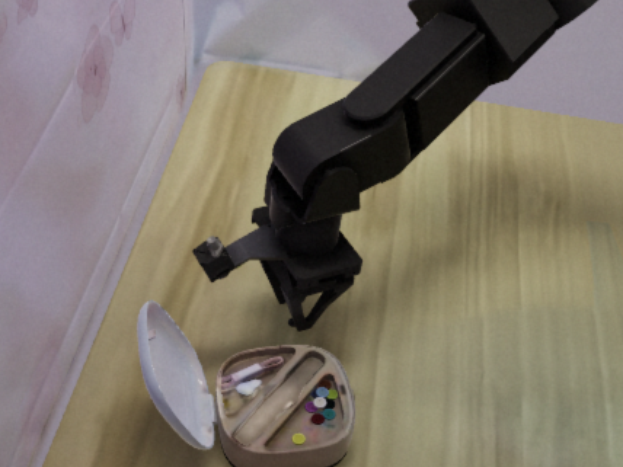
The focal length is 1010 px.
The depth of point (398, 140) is eighty-five centimetres.
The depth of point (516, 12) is ninety centimetres.
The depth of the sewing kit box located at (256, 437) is eighty-five centimetres.
